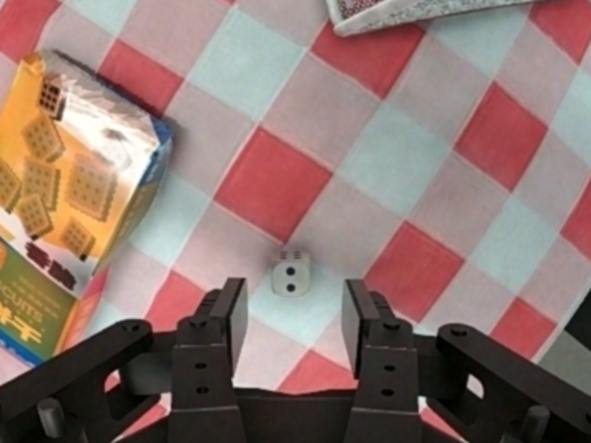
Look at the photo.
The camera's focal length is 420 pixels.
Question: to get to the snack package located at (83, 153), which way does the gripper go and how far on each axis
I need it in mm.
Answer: Left by 92 mm / up by 56 mm / forward by 23 mm

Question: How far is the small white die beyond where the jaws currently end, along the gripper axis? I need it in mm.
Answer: 29 mm

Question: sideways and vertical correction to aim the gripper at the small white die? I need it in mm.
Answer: Left by 2 mm / up by 5 mm

